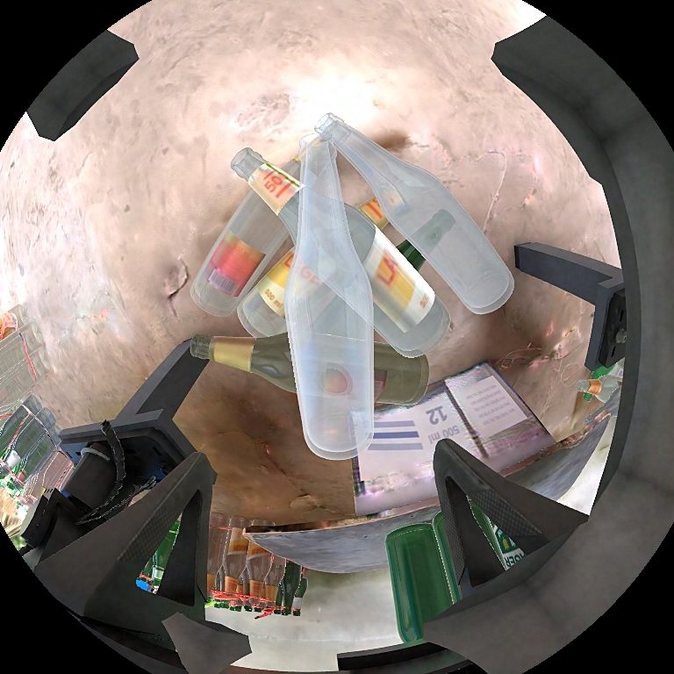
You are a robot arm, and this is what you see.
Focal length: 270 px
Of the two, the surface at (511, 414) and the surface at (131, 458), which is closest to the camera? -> the surface at (131, 458)
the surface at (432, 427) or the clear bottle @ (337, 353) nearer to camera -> the clear bottle @ (337, 353)
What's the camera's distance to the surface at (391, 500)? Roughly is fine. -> 0.29 m
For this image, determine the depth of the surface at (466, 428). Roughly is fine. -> 0.34 m
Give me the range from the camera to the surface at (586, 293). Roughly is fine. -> 0.21 m
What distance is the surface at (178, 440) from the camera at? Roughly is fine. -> 0.17 m
